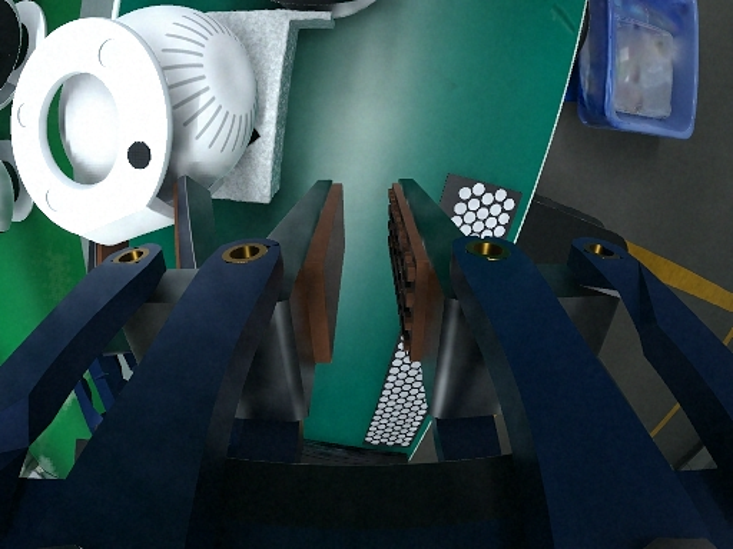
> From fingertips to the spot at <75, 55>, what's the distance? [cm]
12.4 centimetres in a straight line.
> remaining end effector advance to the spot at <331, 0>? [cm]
11.8 centimetres along the approach axis.
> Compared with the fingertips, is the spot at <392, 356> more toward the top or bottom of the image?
The spot at <392, 356> is nearer the bottom of the image than the fingertips.
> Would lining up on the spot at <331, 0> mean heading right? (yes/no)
No
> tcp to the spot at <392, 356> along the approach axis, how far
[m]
0.164 metres from the fingertips.
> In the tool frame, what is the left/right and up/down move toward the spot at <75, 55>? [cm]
Move the gripper 10.5 centimetres left and 6.5 centimetres up.
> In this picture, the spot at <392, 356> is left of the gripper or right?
Right for the spot at <392, 356>.
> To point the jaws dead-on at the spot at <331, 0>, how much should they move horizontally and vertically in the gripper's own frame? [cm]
Move 1.9 centimetres left and 9.5 centimetres up.
